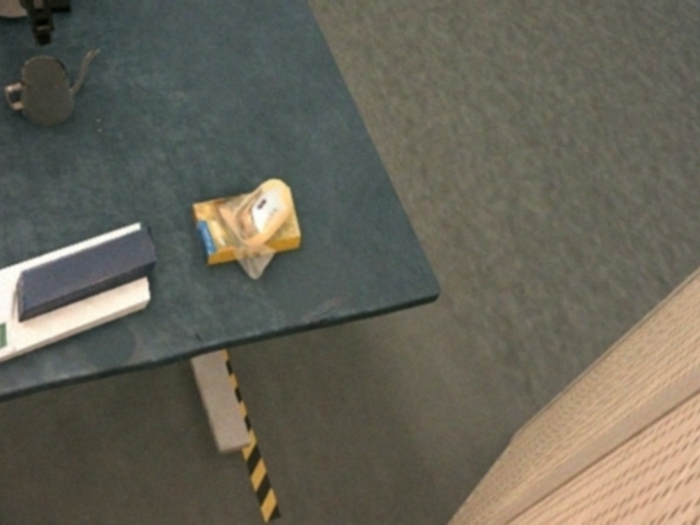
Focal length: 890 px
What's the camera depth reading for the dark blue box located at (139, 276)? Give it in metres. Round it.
Roughly 1.2 m from the viewpoint.
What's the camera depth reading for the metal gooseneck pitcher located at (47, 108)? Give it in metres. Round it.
Roughly 1.3 m from the viewpoint.
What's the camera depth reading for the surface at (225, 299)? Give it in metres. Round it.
Roughly 1.3 m from the viewpoint.
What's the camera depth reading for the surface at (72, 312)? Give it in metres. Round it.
Roughly 1.2 m from the viewpoint.
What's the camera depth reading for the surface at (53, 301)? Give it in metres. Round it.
Roughly 1.1 m from the viewpoint.
